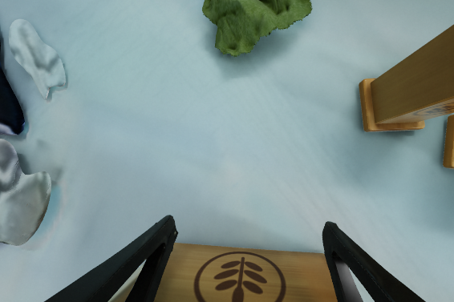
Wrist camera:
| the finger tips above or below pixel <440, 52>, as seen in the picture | below |
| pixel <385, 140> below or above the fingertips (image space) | above |
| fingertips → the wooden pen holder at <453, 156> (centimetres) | 21 |
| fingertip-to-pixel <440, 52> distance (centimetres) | 16 |
